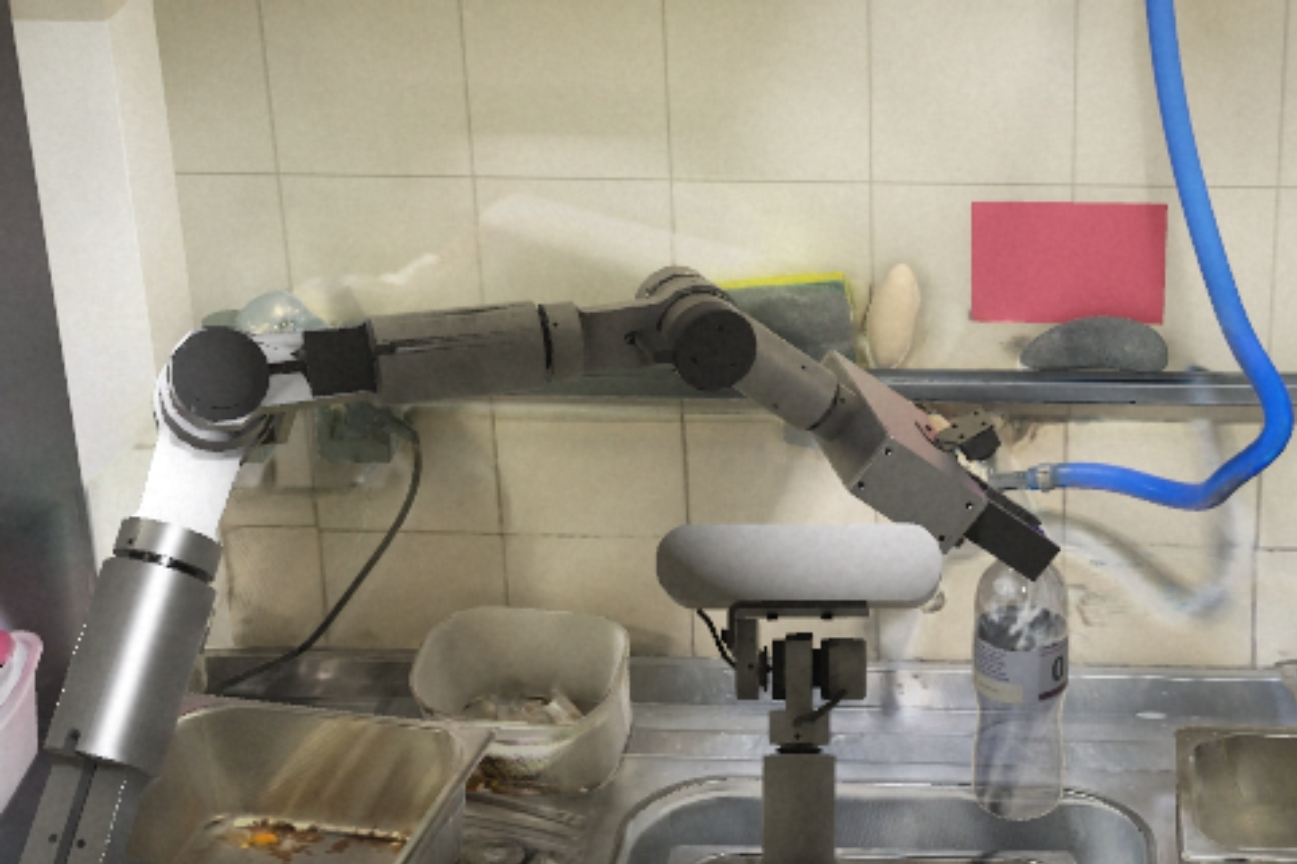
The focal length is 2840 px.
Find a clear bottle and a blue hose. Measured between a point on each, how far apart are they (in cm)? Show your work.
Clear bottle: pixel (1002, 663), depth ≈ 187.6 cm
Blue hose: pixel (1166, 63), depth ≈ 200.7 cm
Offset in the image plane ≈ 43.6 cm
Depth offset = 200.7 - 187.6 = 13.1 cm
Total distance = √(offset in the image plane² + depth offset²) = √(43.6² + 13.1²) = 45.5 cm
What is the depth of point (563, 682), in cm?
237.2
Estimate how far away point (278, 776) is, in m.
2.240
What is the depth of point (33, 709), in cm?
226.2
